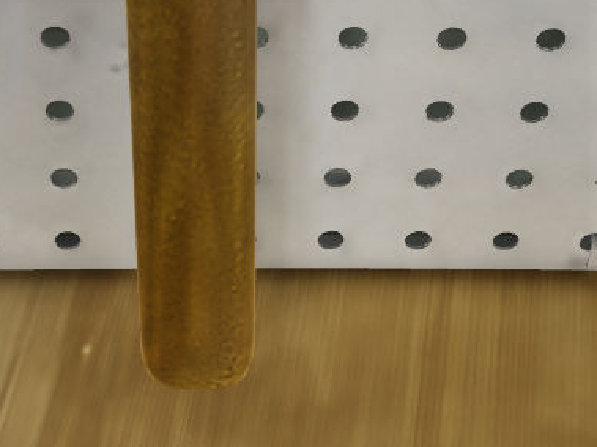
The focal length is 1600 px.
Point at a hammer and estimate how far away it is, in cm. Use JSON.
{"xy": [203, 166], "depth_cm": 34.1}
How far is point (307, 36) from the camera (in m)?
0.407
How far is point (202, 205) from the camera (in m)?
0.347
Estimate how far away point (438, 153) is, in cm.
43.7
